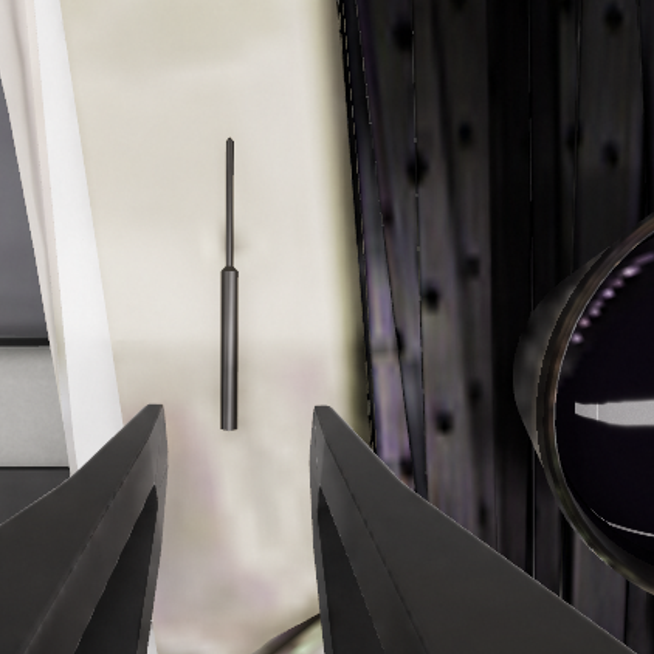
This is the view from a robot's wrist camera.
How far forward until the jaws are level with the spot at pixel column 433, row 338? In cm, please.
1.4 centimeters
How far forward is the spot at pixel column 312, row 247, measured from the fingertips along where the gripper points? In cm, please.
3.3 centimeters
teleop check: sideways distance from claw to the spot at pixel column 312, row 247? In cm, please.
right: 1.5 centimeters
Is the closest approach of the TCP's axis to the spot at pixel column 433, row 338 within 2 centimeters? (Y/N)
N
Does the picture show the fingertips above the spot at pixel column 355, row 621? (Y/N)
Y
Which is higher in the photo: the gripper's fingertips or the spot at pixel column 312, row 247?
the spot at pixel column 312, row 247
